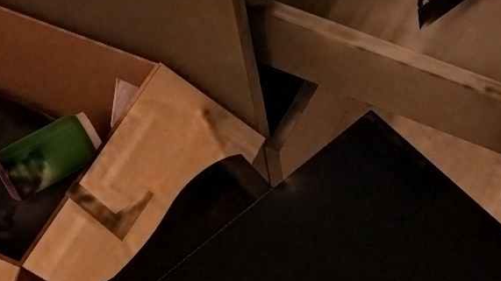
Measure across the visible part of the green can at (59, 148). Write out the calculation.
Real span ~ 12.2 cm
Edge pixels: (2, 180), (94, 129)
Span in the image = sqrt((94 - 2)**2 + (180 - 129)**2) = 105 px
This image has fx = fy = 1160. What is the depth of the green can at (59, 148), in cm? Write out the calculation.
Depth = focal length * real span / span in the image = 1160 * 12.2 / 105 = 134.8 cm
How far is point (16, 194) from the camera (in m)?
1.38
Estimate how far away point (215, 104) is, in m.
1.32
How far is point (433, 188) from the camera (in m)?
0.87
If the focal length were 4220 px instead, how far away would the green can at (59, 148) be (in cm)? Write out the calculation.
Depth = focal length * real span / span in the image = 4220 * 12.2 / 105 = 490.3 cm
